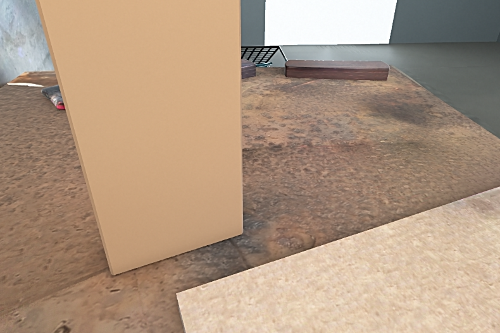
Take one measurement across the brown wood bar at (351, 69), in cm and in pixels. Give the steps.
Actual span ≈ 20.5 cm
Endpoints: (284, 69), (389, 70)
Apparent span = sqrt((389 - 284)^2 + (70 - 69)^2) = 105 px
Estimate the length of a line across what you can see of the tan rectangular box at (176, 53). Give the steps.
Actual span ≈ 11.5 cm
Endpoints: (59, 86), (240, 36)
Apparent span = sqrt((240 - 59)^2 + (86 - 36)^2) = 188 px
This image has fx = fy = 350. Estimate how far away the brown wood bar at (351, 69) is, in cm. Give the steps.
Distance from the camera = focal length * actual span / apparent span = 350 * 20.5 / 105 = 68.3 cm
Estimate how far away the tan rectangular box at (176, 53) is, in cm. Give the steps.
Distance from the camera = focal length * actual span / apparent span = 350 * 11.5 / 188 = 21.4 cm
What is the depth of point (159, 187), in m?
0.262
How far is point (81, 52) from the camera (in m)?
0.200
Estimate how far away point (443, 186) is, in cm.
39.3
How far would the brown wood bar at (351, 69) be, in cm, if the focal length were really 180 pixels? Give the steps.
Distance from the camera = focal length * actual span / apparent span = 180 * 20.5 / 105 = 35.1 cm
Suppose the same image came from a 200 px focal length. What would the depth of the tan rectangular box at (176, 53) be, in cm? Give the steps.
Distance from the camera = focal length * actual span / apparent span = 200 * 11.5 / 188 = 12.2 cm
